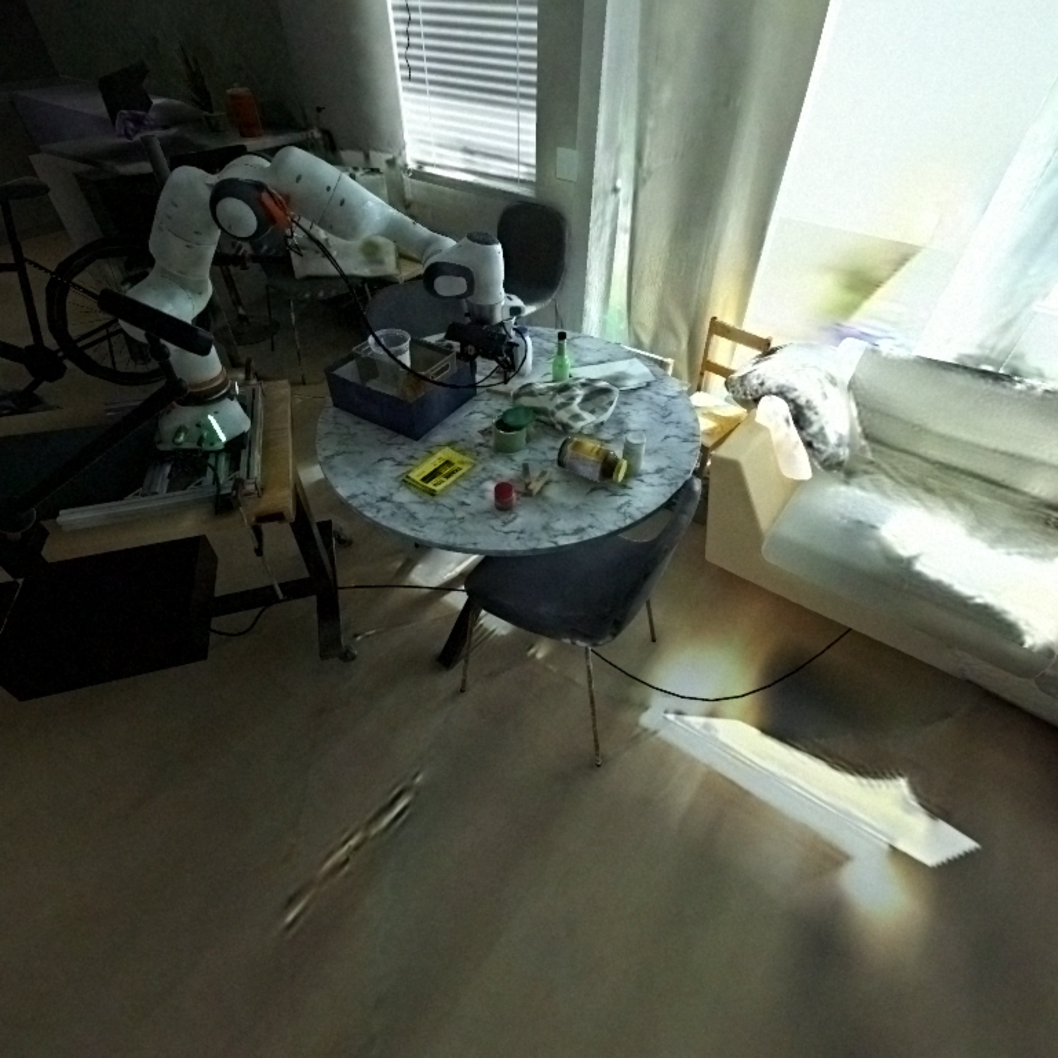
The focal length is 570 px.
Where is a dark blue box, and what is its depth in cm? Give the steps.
Location: (346, 382)
Endpoints: (326, 379), (448, 416)
Size in the image = √((448 − 326)² + (416 − 379)²) = 127 px
Physical size ≈ 34.0 cm
Distance from the camera = focal length × physical size ÷ size in the image = 570 × 34.0 ÷ 127 = 152.6 cm
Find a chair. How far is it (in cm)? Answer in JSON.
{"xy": [548, 597], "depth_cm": 151.7}
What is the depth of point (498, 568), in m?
1.57
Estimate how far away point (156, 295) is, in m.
1.18
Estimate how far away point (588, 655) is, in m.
1.45
